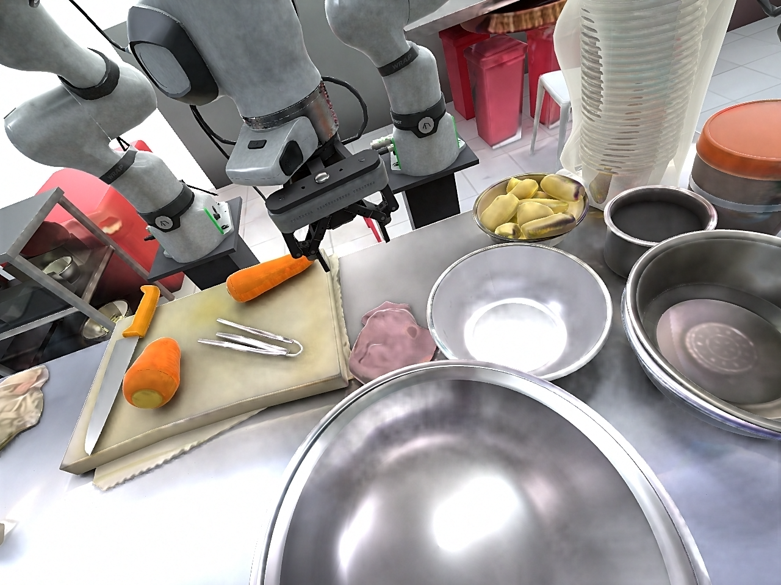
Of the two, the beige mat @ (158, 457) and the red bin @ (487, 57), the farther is the red bin.
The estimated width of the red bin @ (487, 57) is 0.32 m.
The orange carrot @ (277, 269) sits 0.68 m from the camera.
